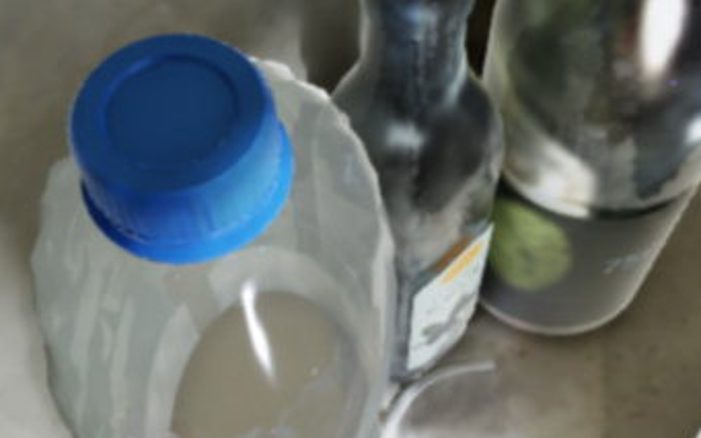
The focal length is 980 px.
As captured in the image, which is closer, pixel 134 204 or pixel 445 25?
pixel 134 204

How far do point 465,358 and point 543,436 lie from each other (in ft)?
0.162

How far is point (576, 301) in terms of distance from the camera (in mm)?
413

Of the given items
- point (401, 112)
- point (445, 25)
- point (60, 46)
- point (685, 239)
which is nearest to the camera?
point (60, 46)

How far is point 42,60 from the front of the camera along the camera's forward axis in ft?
0.713

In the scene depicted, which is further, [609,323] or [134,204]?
[609,323]

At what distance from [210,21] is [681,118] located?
147 mm

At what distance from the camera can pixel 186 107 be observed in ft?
0.597

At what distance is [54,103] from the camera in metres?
0.229

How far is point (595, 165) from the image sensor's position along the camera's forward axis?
32.8cm

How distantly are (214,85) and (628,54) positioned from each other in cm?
15.3

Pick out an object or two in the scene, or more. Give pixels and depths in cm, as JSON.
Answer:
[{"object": "bottle", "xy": [194, 297], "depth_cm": 19.8}]

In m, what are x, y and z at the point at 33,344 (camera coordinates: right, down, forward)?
(-0.090, 0.036, 0.276)

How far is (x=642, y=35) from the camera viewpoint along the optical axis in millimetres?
288

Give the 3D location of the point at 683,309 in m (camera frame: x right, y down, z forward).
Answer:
(0.157, 0.043, 0.461)

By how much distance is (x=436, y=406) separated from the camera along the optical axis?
44.0 centimetres

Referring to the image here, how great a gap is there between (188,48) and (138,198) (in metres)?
0.033

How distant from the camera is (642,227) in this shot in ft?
1.186
